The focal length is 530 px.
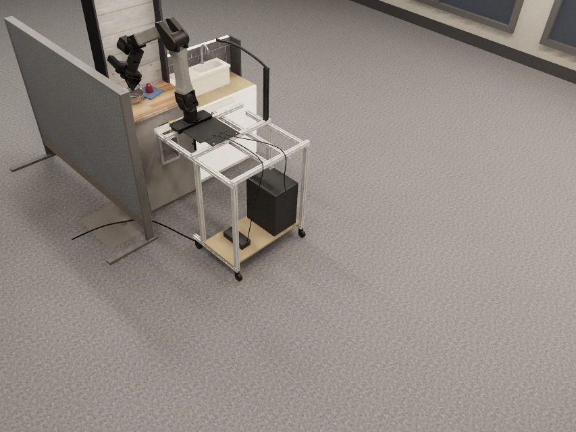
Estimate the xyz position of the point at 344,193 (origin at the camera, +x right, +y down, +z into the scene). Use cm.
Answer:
(32.8, -13.2, 310.1)

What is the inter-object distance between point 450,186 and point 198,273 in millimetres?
1600

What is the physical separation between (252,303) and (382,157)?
1438 mm

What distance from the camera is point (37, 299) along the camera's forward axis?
243.9 cm

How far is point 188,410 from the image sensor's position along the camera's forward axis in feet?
6.743

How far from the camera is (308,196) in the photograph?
3.065m

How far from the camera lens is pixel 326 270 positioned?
8.638ft

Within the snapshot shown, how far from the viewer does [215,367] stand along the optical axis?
2201mm

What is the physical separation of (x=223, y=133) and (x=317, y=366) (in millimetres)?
1083

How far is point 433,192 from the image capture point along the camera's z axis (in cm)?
313.8

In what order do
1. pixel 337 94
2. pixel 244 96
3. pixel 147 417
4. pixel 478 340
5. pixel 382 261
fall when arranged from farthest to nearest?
pixel 337 94, pixel 244 96, pixel 382 261, pixel 478 340, pixel 147 417

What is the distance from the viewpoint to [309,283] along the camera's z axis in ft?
8.406

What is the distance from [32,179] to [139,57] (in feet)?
3.732

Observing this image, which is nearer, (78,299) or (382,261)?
(78,299)

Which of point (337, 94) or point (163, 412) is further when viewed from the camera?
point (337, 94)

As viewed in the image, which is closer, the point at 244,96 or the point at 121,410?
the point at 121,410

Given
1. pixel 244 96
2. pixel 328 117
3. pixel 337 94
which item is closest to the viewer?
pixel 244 96

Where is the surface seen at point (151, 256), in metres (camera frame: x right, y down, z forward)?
(-0.673, 0.202, 2.662)

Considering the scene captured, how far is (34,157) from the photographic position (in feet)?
10.653

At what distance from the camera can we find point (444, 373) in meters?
2.209

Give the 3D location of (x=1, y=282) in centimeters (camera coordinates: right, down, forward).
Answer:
(-131.6, 30.6, 250.7)

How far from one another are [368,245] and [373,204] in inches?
13.66

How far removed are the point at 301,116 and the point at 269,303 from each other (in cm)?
169.6
